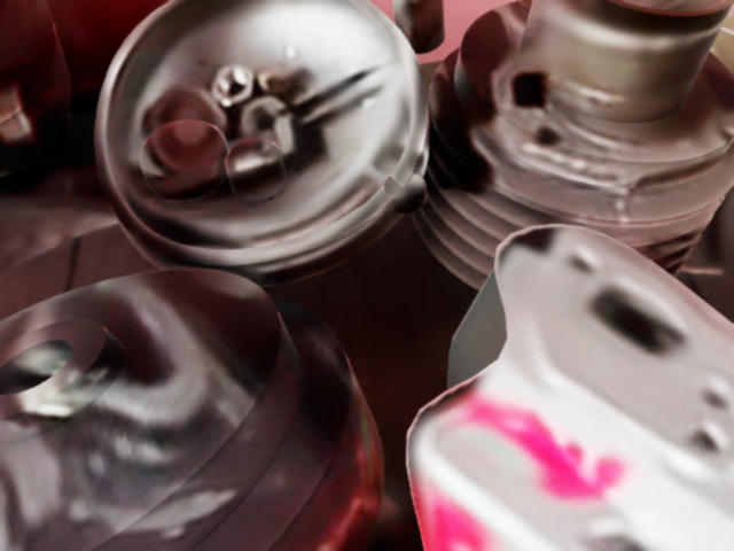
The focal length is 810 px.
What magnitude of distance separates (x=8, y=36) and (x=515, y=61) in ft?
0.747

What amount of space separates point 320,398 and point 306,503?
37 mm

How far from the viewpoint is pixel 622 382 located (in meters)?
0.179

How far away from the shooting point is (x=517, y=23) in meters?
0.313

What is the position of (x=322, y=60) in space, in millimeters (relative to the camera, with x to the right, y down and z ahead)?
(-20, -100, 375)

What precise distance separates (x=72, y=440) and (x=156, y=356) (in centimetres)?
3.4

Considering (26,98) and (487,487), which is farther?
(26,98)

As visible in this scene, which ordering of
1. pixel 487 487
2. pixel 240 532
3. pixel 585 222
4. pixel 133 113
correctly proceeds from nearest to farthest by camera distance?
pixel 487 487 → pixel 240 532 → pixel 585 222 → pixel 133 113

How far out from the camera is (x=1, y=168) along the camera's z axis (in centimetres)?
41.6

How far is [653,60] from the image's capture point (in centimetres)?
25.7

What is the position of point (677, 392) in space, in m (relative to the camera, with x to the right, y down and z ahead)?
(0.068, 0.026, 0.178)

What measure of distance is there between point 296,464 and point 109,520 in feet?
0.167

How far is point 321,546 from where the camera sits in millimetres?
215

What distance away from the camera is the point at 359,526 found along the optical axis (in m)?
0.231

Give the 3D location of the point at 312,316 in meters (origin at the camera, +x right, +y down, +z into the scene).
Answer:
(-0.019, 0.014, 0.279)

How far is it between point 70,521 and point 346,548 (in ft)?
0.247

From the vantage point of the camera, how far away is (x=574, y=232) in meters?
0.219

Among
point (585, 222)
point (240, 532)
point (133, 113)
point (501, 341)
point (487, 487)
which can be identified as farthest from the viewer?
point (133, 113)

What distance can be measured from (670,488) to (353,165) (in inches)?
8.04

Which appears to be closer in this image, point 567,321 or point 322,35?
point 567,321

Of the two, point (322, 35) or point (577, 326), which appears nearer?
point (577, 326)

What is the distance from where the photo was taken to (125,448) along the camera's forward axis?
20.6 cm

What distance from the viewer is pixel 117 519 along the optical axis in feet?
0.621
